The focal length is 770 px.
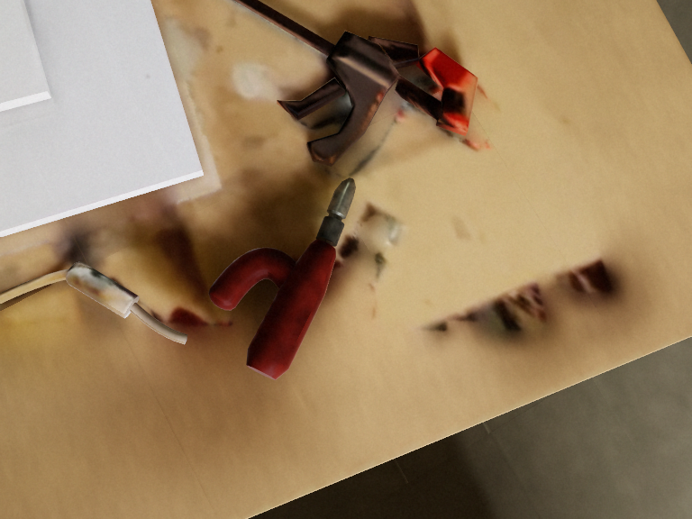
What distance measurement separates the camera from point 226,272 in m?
0.877

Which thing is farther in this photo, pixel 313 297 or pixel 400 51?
pixel 400 51

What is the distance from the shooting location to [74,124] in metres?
0.915

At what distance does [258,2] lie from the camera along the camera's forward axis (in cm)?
98.5

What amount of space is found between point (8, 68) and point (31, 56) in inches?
1.18

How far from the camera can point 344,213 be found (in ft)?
2.972

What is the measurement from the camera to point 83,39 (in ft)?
3.087

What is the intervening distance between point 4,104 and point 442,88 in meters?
0.533

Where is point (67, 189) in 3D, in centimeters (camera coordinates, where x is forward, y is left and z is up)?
(89.7, 32.5, 8.1)

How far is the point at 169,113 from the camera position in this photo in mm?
929

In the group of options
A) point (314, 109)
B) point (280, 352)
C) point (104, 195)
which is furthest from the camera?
point (314, 109)

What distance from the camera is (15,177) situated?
89.5 centimetres

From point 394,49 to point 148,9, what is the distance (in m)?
0.311

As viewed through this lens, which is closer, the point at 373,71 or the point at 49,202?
the point at 49,202

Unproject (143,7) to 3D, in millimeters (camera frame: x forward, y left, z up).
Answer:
(957, 252, 314)

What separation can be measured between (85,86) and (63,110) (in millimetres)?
40

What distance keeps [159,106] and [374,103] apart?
0.263 meters

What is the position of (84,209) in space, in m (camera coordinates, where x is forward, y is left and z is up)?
(0.905, 0.308, 0.059)

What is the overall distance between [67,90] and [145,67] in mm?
97

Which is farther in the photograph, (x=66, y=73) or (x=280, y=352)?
(x=66, y=73)

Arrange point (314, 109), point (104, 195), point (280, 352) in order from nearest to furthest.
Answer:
point (280, 352) → point (104, 195) → point (314, 109)

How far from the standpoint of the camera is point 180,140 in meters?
0.922

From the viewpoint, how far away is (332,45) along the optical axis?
3.207ft
